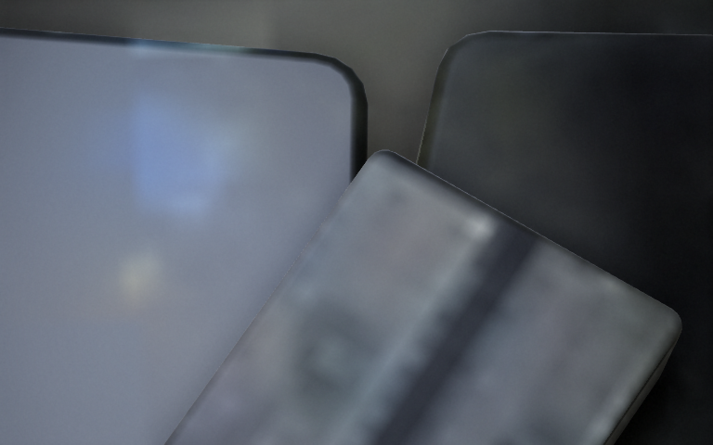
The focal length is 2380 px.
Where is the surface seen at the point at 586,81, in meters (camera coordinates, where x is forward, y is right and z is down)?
(0.518, 0.050, -0.031)

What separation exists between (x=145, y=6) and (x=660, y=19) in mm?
121

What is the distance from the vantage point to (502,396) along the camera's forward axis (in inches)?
17.94

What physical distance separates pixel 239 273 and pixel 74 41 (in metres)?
0.07

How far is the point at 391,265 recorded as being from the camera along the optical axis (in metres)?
0.47

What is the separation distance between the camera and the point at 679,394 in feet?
1.59

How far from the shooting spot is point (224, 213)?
0.50m

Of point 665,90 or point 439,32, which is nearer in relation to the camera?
point 665,90

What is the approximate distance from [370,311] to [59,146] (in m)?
0.08

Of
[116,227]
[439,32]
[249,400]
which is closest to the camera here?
[249,400]

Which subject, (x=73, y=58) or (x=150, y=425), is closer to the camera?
(x=150, y=425)

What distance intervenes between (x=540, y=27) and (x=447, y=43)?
2.3cm

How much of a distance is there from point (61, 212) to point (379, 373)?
3.23 inches

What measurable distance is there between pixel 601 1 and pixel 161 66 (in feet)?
0.38

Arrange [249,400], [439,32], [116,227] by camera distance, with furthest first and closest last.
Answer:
[439,32] > [116,227] > [249,400]

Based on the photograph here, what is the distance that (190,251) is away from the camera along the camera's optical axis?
0.49 m

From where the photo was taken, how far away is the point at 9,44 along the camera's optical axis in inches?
20.13

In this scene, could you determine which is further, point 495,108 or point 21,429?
point 495,108

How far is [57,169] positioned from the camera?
499 mm

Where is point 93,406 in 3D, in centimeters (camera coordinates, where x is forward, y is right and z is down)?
(47.5, -5.3, 3.7)

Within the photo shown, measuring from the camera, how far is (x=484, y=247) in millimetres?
470

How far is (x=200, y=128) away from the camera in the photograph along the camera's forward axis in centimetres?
50.6

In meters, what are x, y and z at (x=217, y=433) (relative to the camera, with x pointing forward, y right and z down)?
(0.448, -0.026, 0.040)
